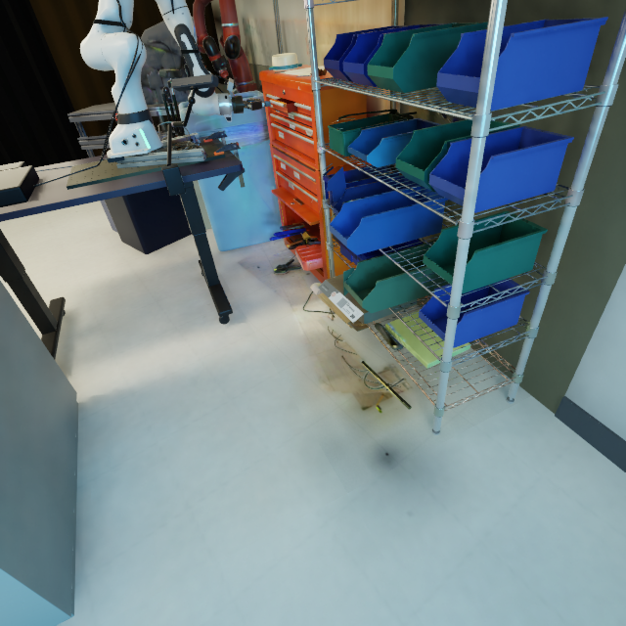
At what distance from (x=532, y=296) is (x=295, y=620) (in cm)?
116.9

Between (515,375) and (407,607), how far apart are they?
0.786 meters

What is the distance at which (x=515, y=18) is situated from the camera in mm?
1043

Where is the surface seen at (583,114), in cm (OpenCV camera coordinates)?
(67.5, -49.4, 97.1)

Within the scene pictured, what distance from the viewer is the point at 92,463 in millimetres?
1372

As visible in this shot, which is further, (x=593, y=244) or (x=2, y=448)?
(x=593, y=244)

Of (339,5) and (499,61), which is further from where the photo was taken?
(339,5)

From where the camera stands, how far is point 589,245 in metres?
1.064

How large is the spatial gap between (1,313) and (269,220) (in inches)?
63.40

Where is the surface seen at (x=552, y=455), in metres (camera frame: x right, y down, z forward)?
(0.768, 0.457, 1.248)

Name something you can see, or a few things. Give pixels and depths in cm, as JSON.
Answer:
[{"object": "bin", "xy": [372, 44], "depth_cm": 121.5}]

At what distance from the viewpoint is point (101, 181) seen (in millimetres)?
1489

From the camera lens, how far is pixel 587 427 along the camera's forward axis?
1255 millimetres

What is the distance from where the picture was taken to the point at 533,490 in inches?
45.88

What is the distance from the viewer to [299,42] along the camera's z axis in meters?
2.135

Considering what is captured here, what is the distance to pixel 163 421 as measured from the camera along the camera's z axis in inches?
58.77

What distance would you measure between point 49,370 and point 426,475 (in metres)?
1.353

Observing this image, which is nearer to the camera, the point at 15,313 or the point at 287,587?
the point at 287,587
